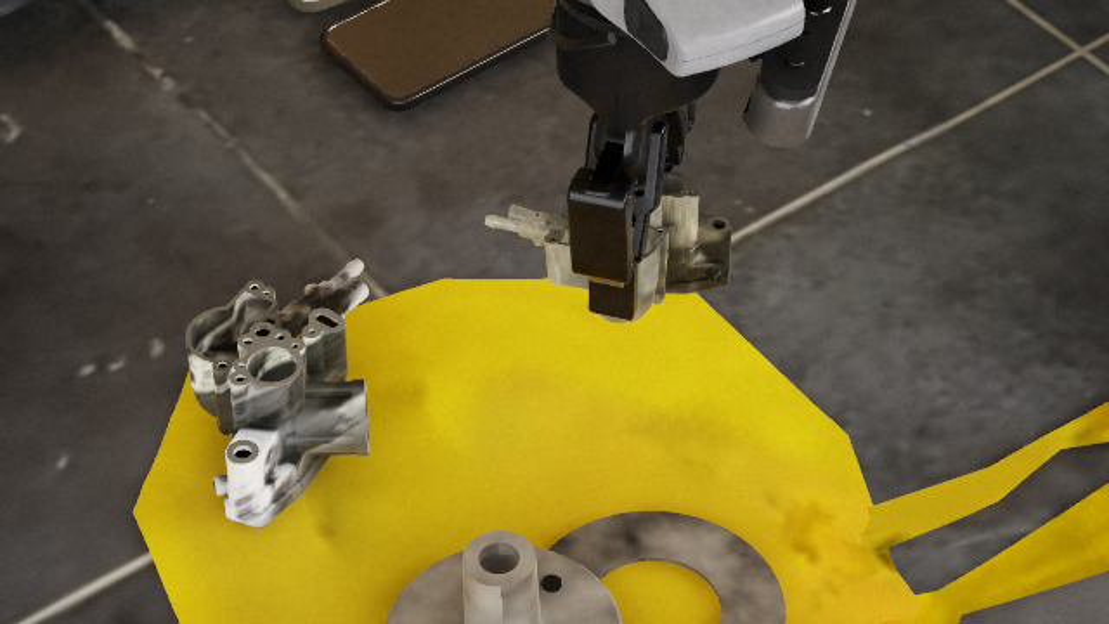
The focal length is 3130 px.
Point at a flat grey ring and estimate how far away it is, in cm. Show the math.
Position in the image: (758, 602)
Opposite edges: (583, 525), (782, 596)
Apparent size = sqrt((782 - 583)^2 + (596 - 525)^2) = 211 px
Physical size: about 10.0 cm
Distance from the camera = focal length * physical size / apparent size = 3130 * 10.0 / 211 = 148.3 cm
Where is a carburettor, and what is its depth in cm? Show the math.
Position in the image: (278, 373)
Opposite edges: (269, 286), (311, 483)
Apparent size = sqrt((311 - 269)^2 + (483 - 286)^2) = 201 px
Physical size: about 9.9 cm
Distance from the camera = focal length * physical size / apparent size = 3130 * 9.9 / 201 = 154.2 cm
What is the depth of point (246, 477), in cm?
143.7
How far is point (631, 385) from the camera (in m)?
1.529
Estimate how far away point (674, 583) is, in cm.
143.9
